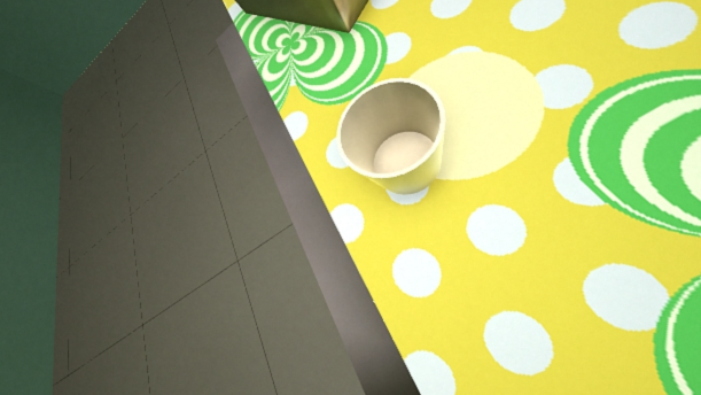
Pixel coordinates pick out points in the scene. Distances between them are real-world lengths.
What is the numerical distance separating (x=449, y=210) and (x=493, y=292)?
0.04m

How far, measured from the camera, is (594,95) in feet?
0.48

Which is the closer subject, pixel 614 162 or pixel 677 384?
pixel 677 384

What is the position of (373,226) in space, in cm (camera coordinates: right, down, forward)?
(1.2, 1.8, 17.0)

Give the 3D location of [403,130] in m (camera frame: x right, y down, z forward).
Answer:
(0.030, -0.041, 0.170)

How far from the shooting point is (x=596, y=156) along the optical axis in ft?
0.46

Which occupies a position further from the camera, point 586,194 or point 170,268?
point 170,268

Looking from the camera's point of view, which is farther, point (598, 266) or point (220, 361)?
point (220, 361)

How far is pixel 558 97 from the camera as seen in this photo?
0.15 meters

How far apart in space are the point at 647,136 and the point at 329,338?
0.86m

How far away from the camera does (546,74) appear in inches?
6.20

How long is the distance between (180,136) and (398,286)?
1.57 metres

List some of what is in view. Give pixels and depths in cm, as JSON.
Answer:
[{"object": "beige cup", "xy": [371, 144], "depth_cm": 16.6}]

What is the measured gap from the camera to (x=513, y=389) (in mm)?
131

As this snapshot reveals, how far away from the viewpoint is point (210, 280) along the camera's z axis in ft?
3.45

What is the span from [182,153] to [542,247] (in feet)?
5.06

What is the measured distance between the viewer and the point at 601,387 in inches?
4.83

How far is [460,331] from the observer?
14.3 centimetres
